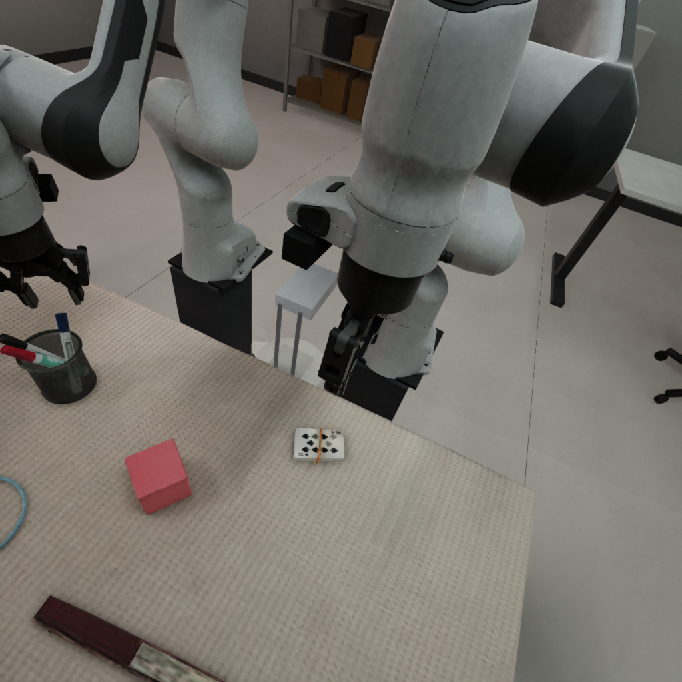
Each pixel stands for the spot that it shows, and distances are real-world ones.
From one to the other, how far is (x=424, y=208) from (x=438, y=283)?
1.473 feet

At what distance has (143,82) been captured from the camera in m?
0.452

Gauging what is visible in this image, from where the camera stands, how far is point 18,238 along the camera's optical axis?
0.471 m

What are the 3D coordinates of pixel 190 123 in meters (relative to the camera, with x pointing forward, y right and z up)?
(0.686, -0.264, 0.382)

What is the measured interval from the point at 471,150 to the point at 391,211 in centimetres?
6.1

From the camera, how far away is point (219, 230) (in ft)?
2.839

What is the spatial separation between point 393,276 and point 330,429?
46.0cm

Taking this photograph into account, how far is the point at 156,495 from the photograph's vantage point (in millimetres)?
551

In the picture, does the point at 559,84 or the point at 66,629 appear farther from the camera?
the point at 66,629

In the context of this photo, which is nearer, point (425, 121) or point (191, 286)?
point (425, 121)

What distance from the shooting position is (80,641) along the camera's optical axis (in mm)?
467

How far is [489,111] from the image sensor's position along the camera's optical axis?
226 millimetres

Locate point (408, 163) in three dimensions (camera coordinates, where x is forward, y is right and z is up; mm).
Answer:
(244, 42, 111)

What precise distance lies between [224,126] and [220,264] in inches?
12.67

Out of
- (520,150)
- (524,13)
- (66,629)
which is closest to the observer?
(524,13)

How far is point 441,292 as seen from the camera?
70.2 centimetres

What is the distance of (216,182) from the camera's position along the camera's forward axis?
806 millimetres
